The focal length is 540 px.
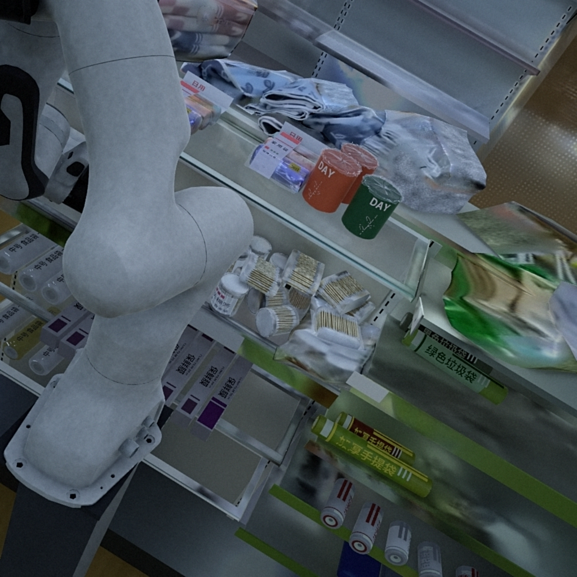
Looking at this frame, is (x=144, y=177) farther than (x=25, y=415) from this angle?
No

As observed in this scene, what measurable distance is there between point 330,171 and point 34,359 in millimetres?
953

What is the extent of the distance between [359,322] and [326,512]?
0.434 metres

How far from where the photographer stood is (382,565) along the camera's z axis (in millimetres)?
1459

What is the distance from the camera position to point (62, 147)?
93.4 cm

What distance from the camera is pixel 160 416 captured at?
33.18 inches

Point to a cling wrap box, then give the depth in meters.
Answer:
[182, 413], 1.155 meters

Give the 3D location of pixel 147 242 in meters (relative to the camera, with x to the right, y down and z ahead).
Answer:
(-0.139, -0.046, 0.532)

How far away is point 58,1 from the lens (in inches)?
20.43

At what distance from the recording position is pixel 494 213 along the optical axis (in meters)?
1.288

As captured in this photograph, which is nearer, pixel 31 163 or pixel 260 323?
pixel 31 163

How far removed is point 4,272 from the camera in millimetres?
1271

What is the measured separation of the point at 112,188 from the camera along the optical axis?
536 millimetres

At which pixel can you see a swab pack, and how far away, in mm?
(324,320), 1074 mm

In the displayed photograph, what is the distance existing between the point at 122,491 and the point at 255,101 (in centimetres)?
83.3

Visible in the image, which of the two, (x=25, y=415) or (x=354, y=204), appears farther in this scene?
(x=354, y=204)

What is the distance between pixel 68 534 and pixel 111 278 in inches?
23.73

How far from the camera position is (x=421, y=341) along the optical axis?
3.673 ft

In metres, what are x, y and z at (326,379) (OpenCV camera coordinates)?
(0.072, 0.173, 1.023)
